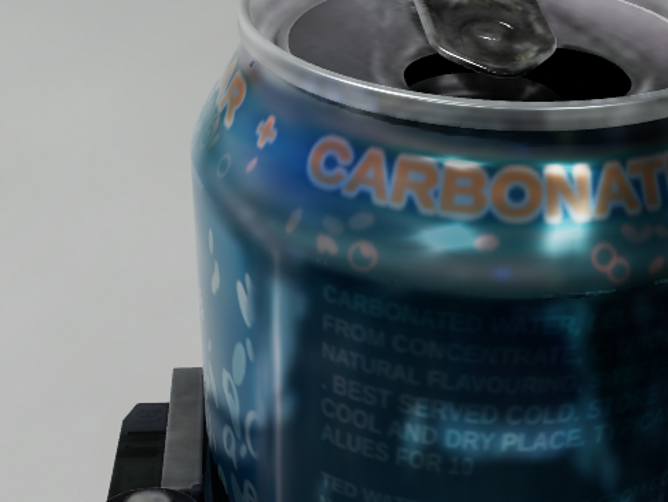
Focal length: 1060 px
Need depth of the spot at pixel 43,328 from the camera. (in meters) 0.419 m
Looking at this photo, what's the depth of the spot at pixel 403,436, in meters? 0.104 m
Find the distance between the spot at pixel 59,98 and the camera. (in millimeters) 576 mm
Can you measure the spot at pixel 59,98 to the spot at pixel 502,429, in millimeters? 512 mm
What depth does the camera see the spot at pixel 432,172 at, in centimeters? 9.4 cm
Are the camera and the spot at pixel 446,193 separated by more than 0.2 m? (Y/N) N
